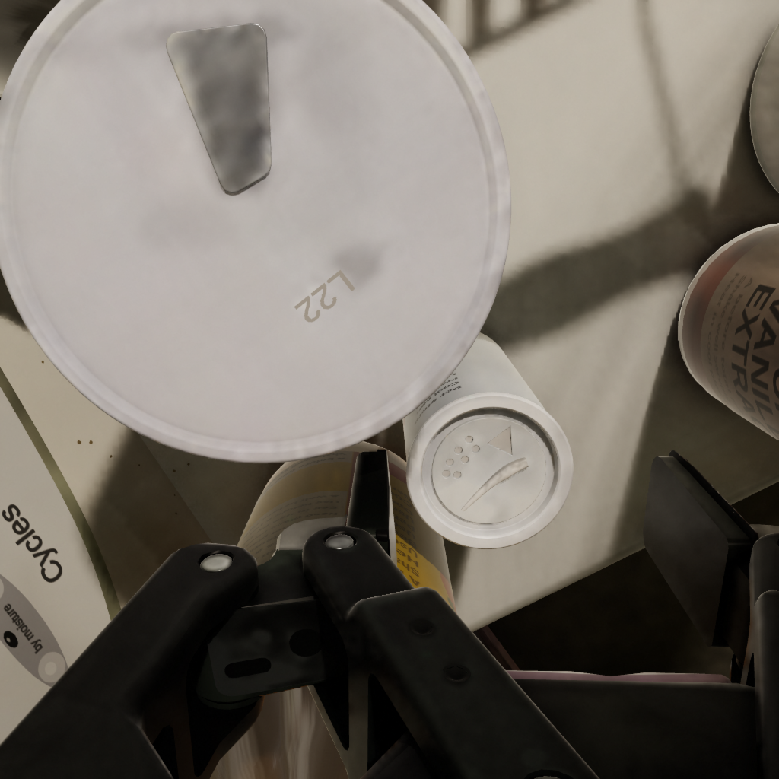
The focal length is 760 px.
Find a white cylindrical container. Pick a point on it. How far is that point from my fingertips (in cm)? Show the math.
Where the fingertips would meet: pixel (519, 487), depth ~ 16.7 cm
White cylindrical container: pixel (504, 456), depth ~ 18.8 cm
Forward = object depth - fingertip depth = 18.8 - 16.7 = 2.1 cm
Right of the fingertips ~ 0.0 cm
Down from the fingertips ~ -0.5 cm
Total distance = sqrt(forward**2 + right**2 + down**2) = sqrt(2.1**2 + 0.0**2 + (-0.5)**2) = 2.2 cm
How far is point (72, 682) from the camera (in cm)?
8.7
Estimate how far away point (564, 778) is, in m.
0.069
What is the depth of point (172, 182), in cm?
12.3
